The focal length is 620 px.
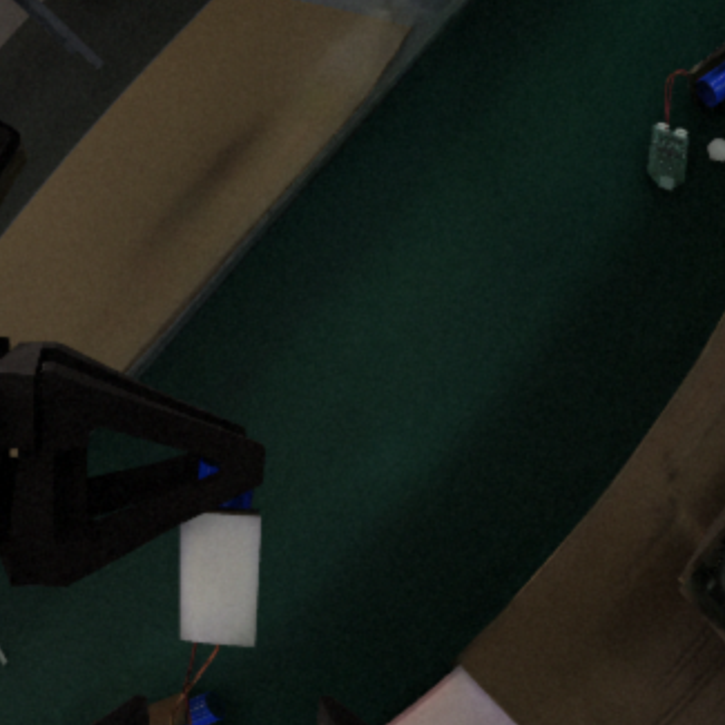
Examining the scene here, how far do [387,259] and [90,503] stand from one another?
10.90 inches

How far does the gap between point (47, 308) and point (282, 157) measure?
0.905 feet

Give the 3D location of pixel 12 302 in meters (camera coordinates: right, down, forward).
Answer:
(-0.369, -0.058, 0.577)

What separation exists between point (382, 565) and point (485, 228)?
22.2 centimetres

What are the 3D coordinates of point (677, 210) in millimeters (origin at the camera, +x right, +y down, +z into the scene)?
(201, -87, 347)

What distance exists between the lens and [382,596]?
0.339m

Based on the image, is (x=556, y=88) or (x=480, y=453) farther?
(x=556, y=88)

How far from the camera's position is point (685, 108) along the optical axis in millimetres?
365

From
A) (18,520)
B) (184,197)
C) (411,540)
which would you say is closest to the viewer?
(18,520)

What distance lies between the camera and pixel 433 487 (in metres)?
0.353

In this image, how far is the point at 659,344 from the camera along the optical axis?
327 mm

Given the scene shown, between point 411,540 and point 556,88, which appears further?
point 556,88

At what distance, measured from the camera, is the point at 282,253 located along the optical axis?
464mm

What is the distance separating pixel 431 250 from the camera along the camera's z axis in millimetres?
411

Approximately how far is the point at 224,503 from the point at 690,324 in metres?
0.273

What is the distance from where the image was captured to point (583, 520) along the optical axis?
0.300 meters

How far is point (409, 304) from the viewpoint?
0.403 meters
